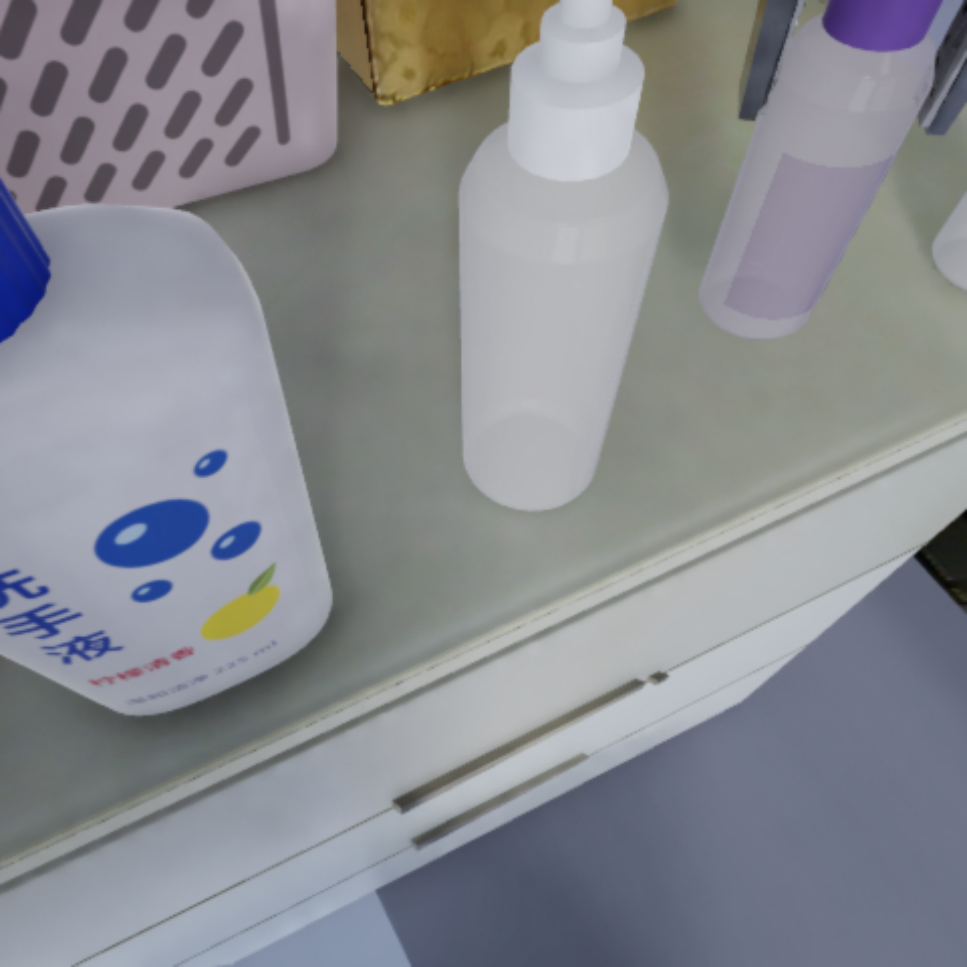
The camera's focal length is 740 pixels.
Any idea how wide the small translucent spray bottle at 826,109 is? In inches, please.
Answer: 1.5 in
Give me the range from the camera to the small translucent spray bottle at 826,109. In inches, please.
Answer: 7.3 in
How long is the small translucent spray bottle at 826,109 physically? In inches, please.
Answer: 3.5 in
